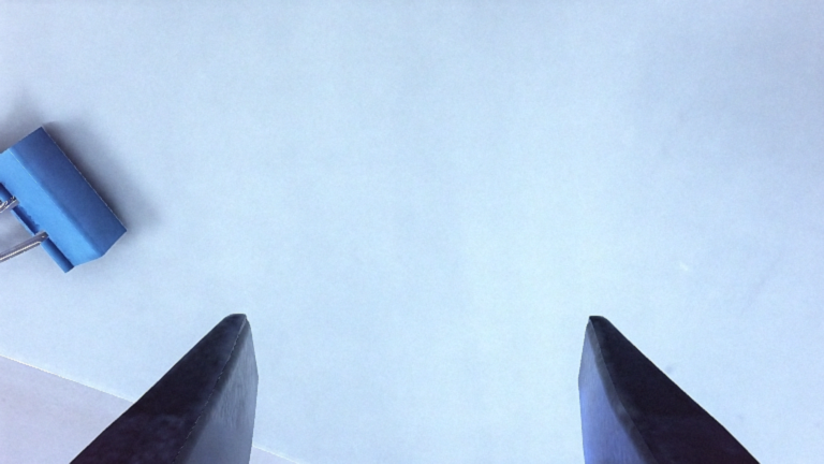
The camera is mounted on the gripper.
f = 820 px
(1) distance left right from fingers to the blue clip?
Solution: 6.7 cm to the left
(2) how far in front of the tool tip is the spot at pixel (x=141, y=129), along the approach
Solution: 7.3 cm
(3) Could you work out how far sideways the hand has to go to line up with the spot at pixel (x=163, y=120)?
Solution: 4.8 cm to the left
(4) For alignment with the spot at pixel (x=534, y=219), is a rightward move of the end effector required? (yes/no)
Solution: yes
(5) How far do I shift left or right to line up with the spot at pixel (x=141, y=129)?
Solution: 5.3 cm to the left
